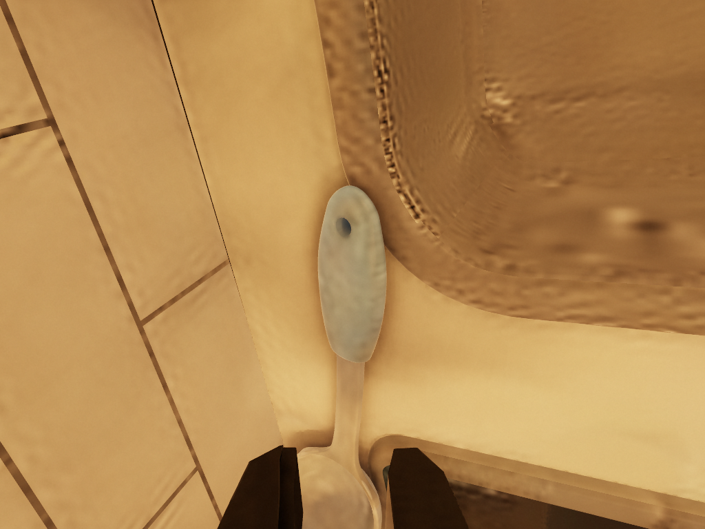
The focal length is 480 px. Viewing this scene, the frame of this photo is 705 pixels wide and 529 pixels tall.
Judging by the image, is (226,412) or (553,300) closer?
(553,300)

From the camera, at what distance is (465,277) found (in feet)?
0.364

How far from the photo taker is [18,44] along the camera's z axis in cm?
9.2

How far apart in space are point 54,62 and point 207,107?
3.6cm

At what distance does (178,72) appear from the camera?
125 millimetres

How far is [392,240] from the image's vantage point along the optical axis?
11.5cm

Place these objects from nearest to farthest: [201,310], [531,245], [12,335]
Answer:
[12,335]
[531,245]
[201,310]

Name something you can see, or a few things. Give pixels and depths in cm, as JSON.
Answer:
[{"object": "kitchen utensil", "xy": [362, 255], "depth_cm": 11.2}]

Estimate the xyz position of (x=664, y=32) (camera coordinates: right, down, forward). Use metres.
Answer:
(0.086, -0.064, 0.134)

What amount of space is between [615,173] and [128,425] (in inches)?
6.03

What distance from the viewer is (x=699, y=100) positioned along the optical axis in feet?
0.449

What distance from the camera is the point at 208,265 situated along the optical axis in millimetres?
141

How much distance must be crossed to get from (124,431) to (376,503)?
0.261 feet

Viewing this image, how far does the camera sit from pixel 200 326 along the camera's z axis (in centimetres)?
14.0

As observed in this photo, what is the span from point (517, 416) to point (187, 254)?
0.327 feet

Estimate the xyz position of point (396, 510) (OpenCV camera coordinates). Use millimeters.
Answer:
(9, 48, 94)

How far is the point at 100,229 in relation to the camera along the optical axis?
0.359ft

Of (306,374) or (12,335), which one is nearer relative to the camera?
(12,335)
